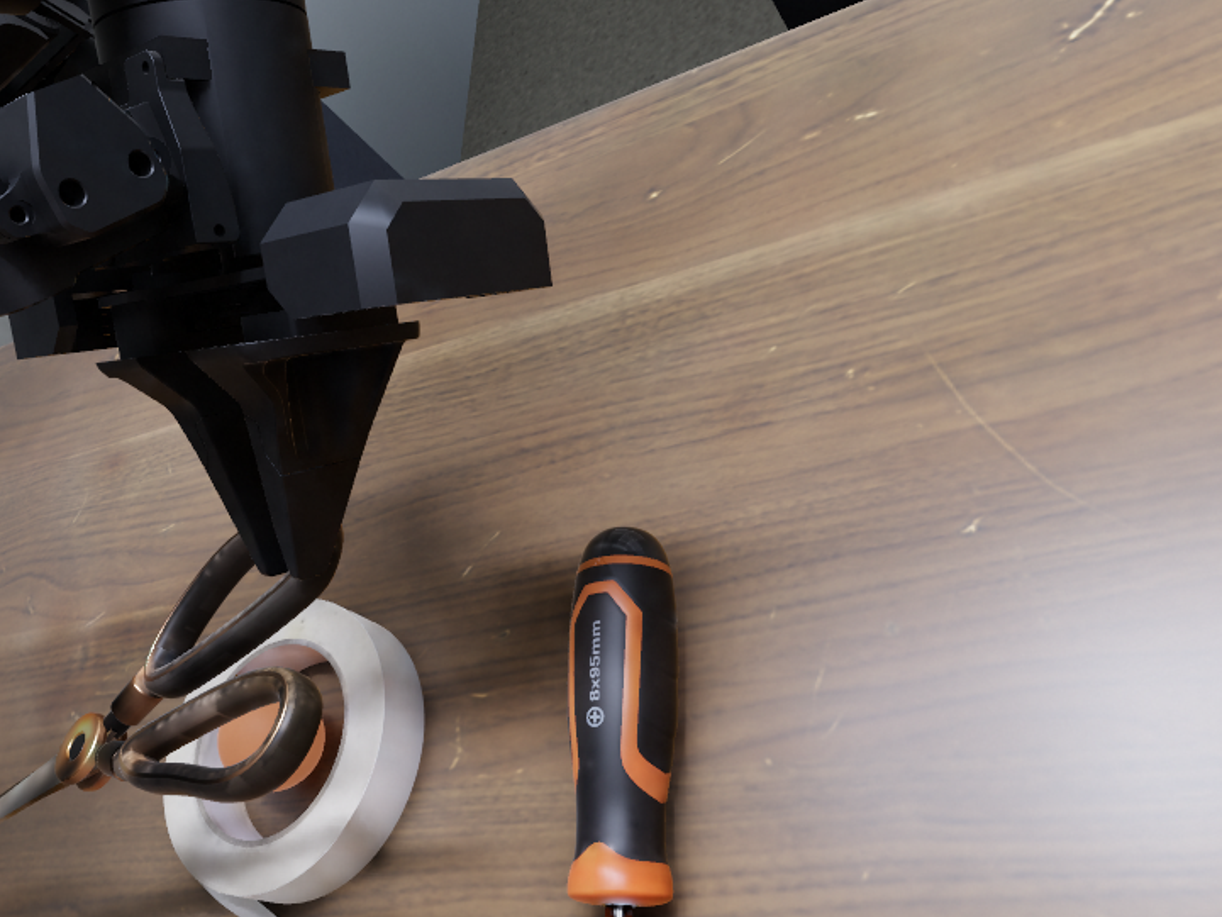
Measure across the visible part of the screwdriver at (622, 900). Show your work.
Physical size ≈ 2.9 cm
Edges: (573, 900), (671, 900)
Apparent size = 671 - 573 = 98 px
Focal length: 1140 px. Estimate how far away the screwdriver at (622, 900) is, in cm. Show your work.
Depth = focal length × physical size / apparent size = 1140 × 2.9 / 98 = 33.7 cm
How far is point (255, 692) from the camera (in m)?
0.322
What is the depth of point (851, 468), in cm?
38.3
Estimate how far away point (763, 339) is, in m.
0.424
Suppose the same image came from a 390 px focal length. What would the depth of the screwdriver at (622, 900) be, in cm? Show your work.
Depth = focal length × physical size / apparent size = 390 × 2.9 / 98 = 11.5 cm
